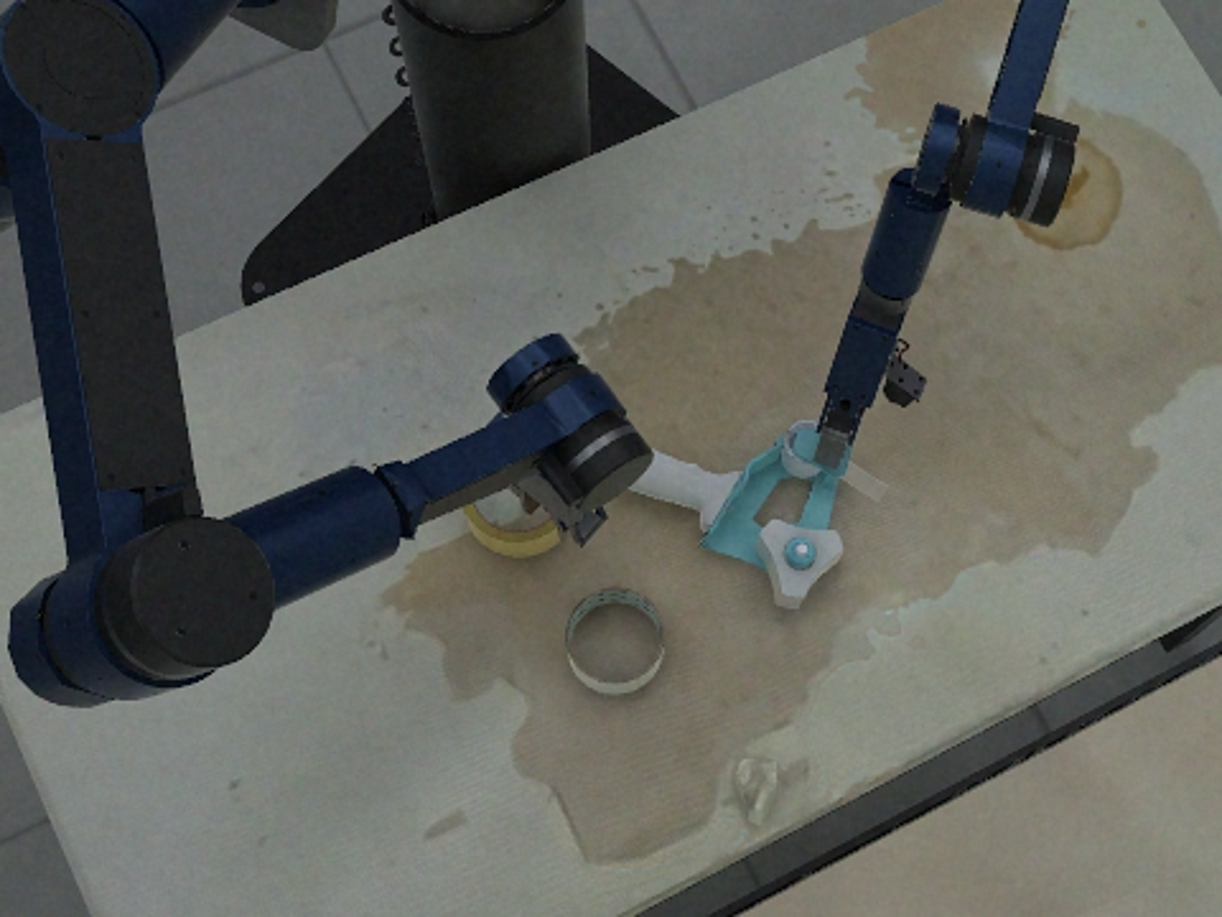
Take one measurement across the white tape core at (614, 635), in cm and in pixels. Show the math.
Actual size ≈ 9.0 cm
Endpoints: (614, 585), (614, 695)
Apparent size = 695 - 585 = 110 px
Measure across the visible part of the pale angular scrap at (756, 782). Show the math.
Actual size ≈ 5.3 cm
Endpoints: (756, 759), (756, 824)
Apparent size = 824 - 759 = 65 px
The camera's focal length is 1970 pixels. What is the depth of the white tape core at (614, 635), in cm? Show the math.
Depth = focal length * actual size / apparent size = 1970 * 9.0 / 110 = 161.2 cm
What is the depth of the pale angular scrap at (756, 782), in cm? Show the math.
Depth = focal length * actual size / apparent size = 1970 * 5.3 / 65 = 160.6 cm
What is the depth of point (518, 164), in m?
1.761
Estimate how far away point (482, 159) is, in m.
1.748
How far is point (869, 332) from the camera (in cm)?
147.3
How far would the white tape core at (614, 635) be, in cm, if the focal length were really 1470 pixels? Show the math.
Depth = focal length * actual size / apparent size = 1470 * 9.0 / 110 = 120.3 cm
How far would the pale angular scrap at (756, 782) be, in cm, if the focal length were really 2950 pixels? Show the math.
Depth = focal length * actual size / apparent size = 2950 * 5.3 / 65 = 240.5 cm
